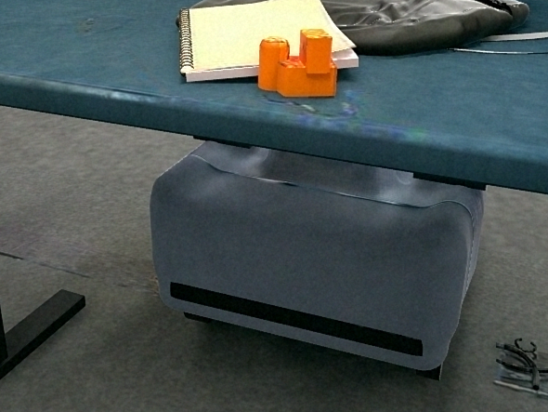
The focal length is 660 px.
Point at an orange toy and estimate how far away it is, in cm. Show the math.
Pixel: (315, 48)
Edge pixels: (259, 62), (334, 62)
Size in the image = 334 - 259 = 75 px
Actual size ≈ 5.9 cm
Distance = focal length · actual size / size in the image = 660 · 5.9 / 75 = 51.9 cm
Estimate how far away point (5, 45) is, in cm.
65.6
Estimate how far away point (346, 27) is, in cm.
66.0
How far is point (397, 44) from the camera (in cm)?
63.1
